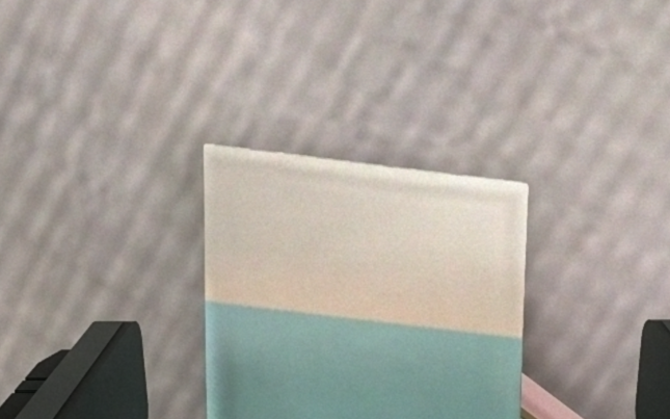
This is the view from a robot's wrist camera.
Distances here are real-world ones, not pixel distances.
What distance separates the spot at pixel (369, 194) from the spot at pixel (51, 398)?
Roughly 8 centimeters
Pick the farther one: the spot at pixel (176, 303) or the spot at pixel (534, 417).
The spot at pixel (176, 303)
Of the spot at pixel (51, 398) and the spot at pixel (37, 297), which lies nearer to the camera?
The spot at pixel (51, 398)
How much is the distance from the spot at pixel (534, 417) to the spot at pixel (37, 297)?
Roughly 14 centimeters
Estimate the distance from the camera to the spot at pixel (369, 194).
Roughly 18 centimeters
